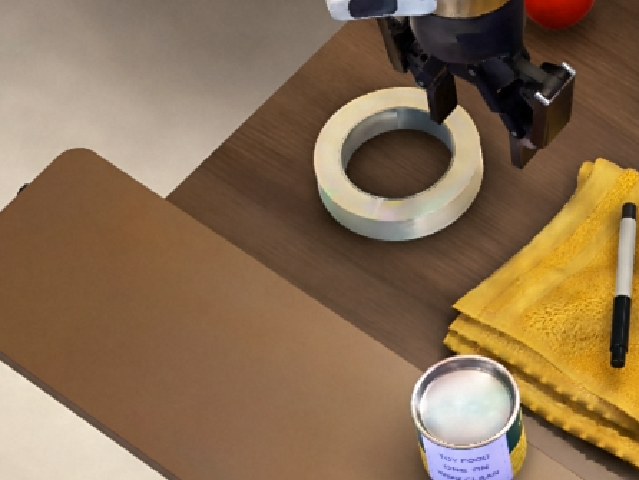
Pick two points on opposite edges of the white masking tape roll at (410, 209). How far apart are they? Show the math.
Real size ≈ 11.2 cm
Edge pixels: (316, 175), (481, 152)
Size in pixels = √((481 − 316)² + (175 − 152)²) = 167 px
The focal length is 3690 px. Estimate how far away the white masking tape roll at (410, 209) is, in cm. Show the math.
Depth = focal length × real size / size in pixels = 3690 × 11.2 / 167 = 247.5 cm
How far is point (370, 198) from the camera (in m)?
2.487
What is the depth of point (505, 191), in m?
2.508
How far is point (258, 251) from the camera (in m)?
2.502
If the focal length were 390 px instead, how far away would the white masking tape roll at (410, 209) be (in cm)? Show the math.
Depth = focal length × real size / size in pixels = 390 × 11.2 / 167 = 26.2 cm
